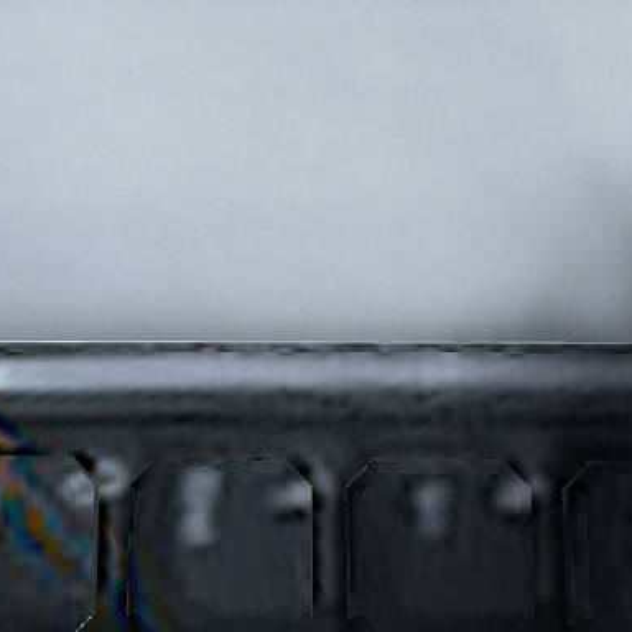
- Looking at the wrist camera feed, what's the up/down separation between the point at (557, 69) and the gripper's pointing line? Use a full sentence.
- The up/down move of the end effector in its own frame that lines it up with the point at (557, 69) is 0.4 inches up.
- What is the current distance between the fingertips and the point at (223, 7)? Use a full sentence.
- The Euclidean distance from the gripper fingertips to the point at (223, 7) is 0.9 inches.
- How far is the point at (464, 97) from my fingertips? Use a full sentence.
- The straight-line distance between the gripper tips and the point at (464, 97) is 0.9 inches.
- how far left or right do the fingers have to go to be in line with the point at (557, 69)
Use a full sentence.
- Laterally, the point at (557, 69) lies away from the gripper tips by 1.2 inches right.
